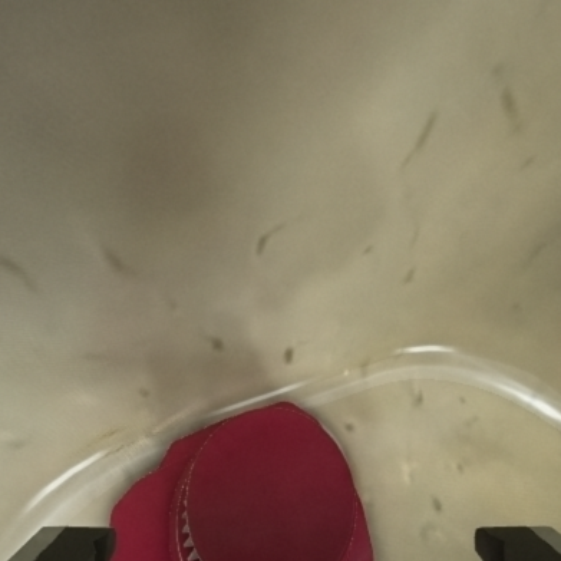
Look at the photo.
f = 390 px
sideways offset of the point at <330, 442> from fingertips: 1.3 cm to the right
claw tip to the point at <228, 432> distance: 3.9 cm
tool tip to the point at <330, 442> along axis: 3.1 cm
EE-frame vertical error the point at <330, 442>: 1.4 cm up
